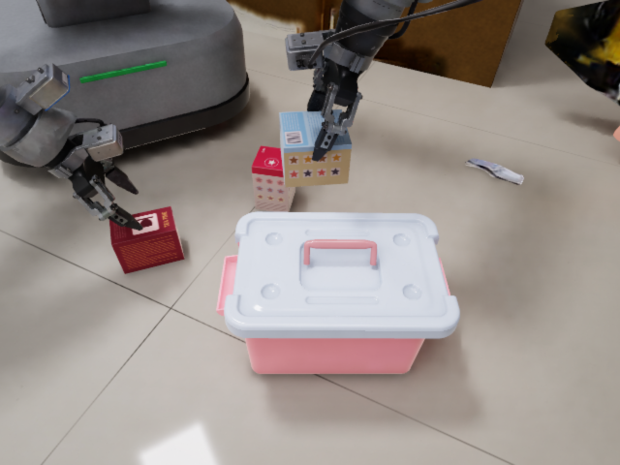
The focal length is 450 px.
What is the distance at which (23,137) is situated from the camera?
22.08 inches

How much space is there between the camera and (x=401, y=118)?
3.755ft

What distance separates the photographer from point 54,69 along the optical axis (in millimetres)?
552

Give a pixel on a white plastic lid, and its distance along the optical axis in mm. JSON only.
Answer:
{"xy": [316, 296], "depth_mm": 541}

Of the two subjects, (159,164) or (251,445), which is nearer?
(251,445)

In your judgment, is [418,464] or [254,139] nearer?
[418,464]

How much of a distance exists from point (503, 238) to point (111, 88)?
806 mm

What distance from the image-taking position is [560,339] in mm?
711

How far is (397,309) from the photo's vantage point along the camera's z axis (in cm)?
53.0

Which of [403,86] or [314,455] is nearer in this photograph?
[314,455]

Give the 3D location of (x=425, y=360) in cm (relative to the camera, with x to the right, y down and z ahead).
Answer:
(17.8, 19.7, 68.1)

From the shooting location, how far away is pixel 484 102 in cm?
121.0

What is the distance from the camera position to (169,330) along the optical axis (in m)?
0.708

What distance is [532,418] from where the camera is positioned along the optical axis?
0.623 metres

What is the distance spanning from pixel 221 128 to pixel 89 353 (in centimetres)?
61.7

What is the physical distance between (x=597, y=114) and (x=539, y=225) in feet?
1.696

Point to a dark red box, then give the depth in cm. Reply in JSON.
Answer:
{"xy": [157, 222], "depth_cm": 76.2}

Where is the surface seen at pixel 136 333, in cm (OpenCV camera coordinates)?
(-27.4, 15.9, 70.4)

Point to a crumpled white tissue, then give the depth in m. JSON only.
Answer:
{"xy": [512, 177], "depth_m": 0.984}

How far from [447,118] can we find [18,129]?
94.6 centimetres
